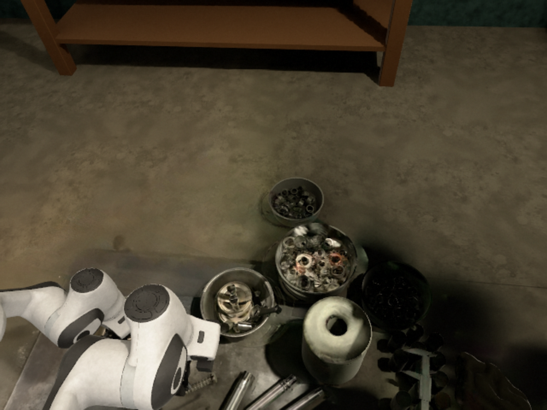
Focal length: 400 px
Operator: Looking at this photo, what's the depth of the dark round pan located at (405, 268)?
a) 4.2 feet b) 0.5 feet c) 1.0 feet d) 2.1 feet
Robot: a) 4.2 feet
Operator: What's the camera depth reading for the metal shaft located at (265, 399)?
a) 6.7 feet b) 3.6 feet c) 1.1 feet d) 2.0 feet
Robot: b) 3.6 feet
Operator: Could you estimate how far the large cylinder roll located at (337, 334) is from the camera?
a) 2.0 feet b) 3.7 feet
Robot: b) 3.7 feet
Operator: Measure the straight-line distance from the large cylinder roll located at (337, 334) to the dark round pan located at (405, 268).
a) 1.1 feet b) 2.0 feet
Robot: a) 1.1 feet
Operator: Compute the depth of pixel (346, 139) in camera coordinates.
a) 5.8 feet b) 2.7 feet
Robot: a) 5.8 feet
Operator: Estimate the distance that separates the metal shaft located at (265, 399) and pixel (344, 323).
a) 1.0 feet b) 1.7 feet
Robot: a) 1.0 feet
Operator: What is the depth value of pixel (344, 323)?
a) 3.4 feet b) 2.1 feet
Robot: a) 3.4 feet
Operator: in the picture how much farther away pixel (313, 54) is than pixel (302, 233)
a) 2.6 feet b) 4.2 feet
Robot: a) 2.6 feet
